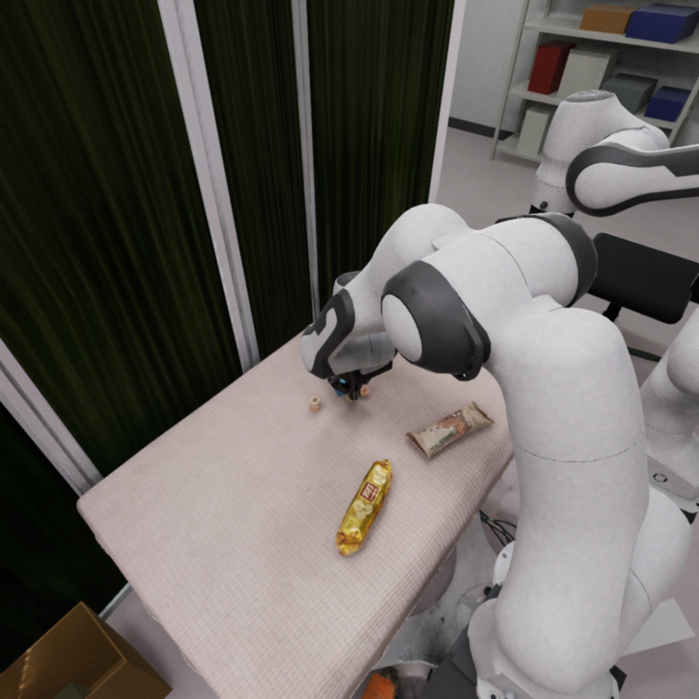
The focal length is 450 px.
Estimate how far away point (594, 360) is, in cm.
33.7
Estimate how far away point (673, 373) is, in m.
0.696
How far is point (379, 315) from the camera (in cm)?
58.1
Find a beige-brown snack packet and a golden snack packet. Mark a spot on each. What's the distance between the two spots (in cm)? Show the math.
Beige-brown snack packet: pixel (457, 421), depth ≈ 100.4 cm
Golden snack packet: pixel (353, 534), depth ≈ 80.8 cm
Gap across the image ≈ 29.1 cm
Depth gap = 100.4 - 80.8 = 19.6 cm
Total distance = sqrt(gap across the image^2 + depth gap^2) = sqrt(29.1^2 + 19.6^2) = 35.1 cm
